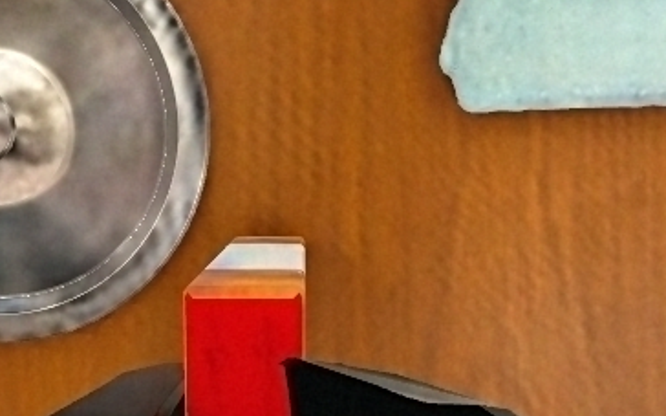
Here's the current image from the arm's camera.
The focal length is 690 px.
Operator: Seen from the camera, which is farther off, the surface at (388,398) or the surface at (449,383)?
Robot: The surface at (449,383).
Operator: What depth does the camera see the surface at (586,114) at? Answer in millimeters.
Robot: Around 169 mm.
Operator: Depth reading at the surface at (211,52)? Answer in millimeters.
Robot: Around 164 mm.
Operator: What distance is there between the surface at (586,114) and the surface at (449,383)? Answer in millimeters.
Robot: Around 73 mm.
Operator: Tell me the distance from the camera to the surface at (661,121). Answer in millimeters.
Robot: Around 170 mm.
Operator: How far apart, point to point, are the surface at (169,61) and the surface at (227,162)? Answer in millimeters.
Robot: Around 27 mm.
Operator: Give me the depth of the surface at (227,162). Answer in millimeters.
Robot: Around 166 mm.
